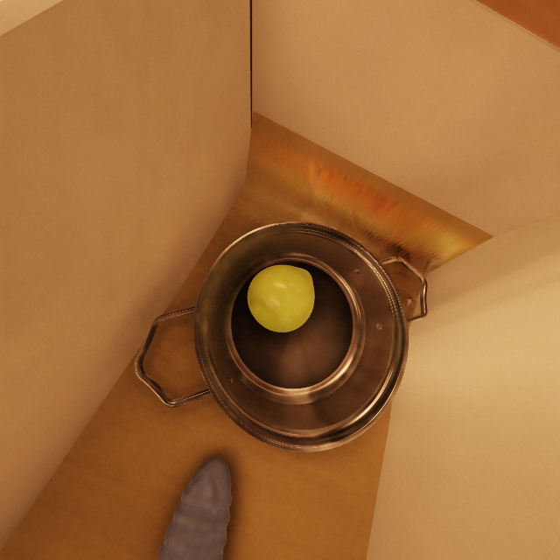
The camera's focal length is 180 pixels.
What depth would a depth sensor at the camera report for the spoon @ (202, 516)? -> 0.070 m from the camera.
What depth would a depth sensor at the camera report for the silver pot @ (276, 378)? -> 0.098 m from the camera.
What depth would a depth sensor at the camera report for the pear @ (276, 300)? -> 0.075 m from the camera.
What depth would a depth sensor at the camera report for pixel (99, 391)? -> 0.080 m from the camera.
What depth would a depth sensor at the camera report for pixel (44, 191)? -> 0.035 m from the camera.
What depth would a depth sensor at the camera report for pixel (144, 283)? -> 0.075 m from the camera.
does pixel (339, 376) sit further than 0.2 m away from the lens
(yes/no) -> no
